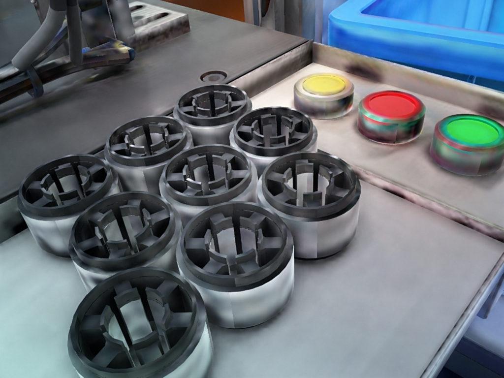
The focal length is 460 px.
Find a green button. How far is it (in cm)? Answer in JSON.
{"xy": [468, 135], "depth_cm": 18.7}
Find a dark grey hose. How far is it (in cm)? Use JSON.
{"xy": [72, 24], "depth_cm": 21.0}
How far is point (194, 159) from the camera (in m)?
0.169
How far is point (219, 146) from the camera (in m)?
0.175
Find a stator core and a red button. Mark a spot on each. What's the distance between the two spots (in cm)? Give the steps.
Stator core: pixel (105, 309), depth ≈ 11.9 cm
Red button: pixel (380, 107), depth ≈ 20.9 cm
Difference in the image plane ≈ 11.9 cm
Depth difference = 20.9 − 11.9 = 9.0 cm
Total distance = √(difference in the image plane² + depth difference²) = √(11.9² + 9.0²) = 14.9 cm
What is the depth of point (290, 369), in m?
0.128
